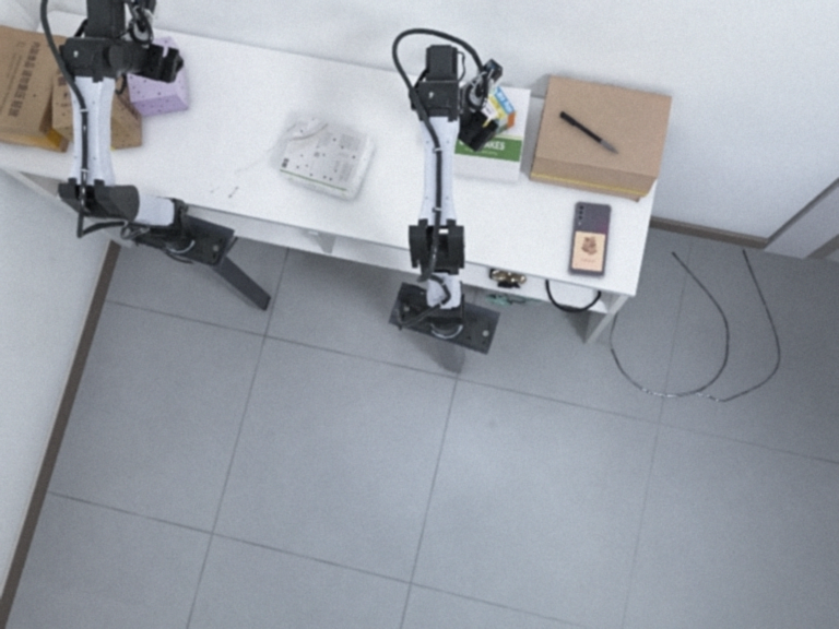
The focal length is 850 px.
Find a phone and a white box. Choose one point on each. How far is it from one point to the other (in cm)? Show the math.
Phone: pixel (583, 257), depth ≈ 183.8 cm
White box: pixel (307, 152), depth ≈ 186.7 cm
Offset across the image ≈ 64.1 cm
Depth offset = 186.7 − 183.8 = 2.9 cm
Total distance = √(offset across the image² + depth offset²) = √(64.1² + 2.9²) = 64.2 cm
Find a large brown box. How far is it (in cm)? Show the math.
Position in the image: (647, 128)
Edges: (538, 126), (663, 151)
Size in pixels = √((663 − 538)² + (151 − 126)²) = 127 px
Real size ≈ 25.6 cm
Depth = focal length × real size / size in pixels = 850 × 25.6 / 127 = 171.3 cm
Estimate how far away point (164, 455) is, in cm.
253.8
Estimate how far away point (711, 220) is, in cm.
242.3
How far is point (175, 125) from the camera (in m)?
1.979
